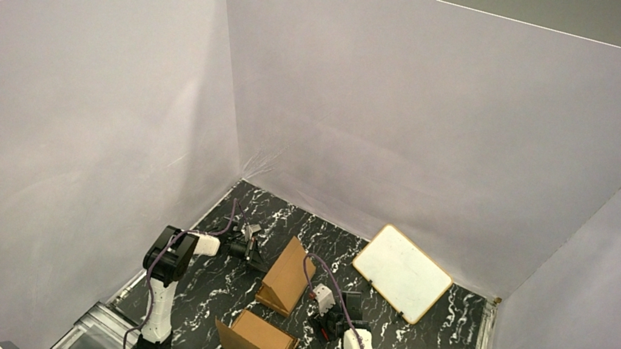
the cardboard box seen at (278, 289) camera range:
1.2m.
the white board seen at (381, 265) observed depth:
1.3m.
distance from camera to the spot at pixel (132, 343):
1.1m.
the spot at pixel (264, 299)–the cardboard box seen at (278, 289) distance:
0.1m.
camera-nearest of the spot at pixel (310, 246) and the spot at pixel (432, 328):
The spot at pixel (432, 328).
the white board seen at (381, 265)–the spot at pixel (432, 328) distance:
0.3m.
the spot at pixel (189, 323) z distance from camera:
1.2m.
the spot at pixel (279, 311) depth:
1.2m.
